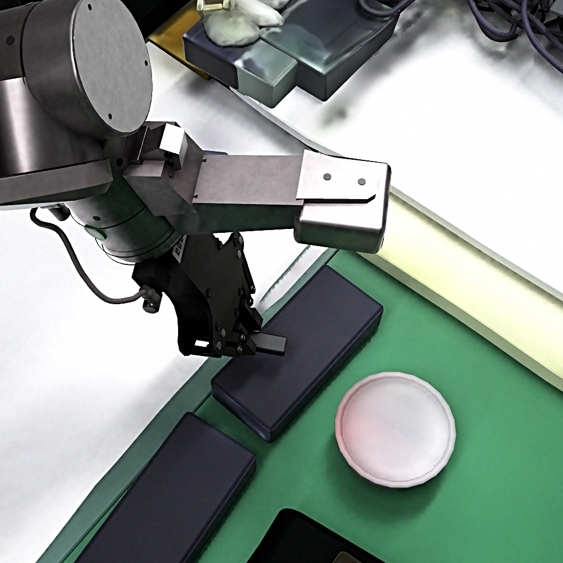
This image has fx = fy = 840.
How far is the cup located at <408, 440> from me, looking through this camera?
24 inches.
How far is the dark box located at <224, 32> from me, looking through this camera?
29 inches.
How far is the surface at <528, 280> from me, looking through this camera?
27 inches.
How far is the dark rectangular block located at <344, 313> from me, looking through this camera?
26 inches.
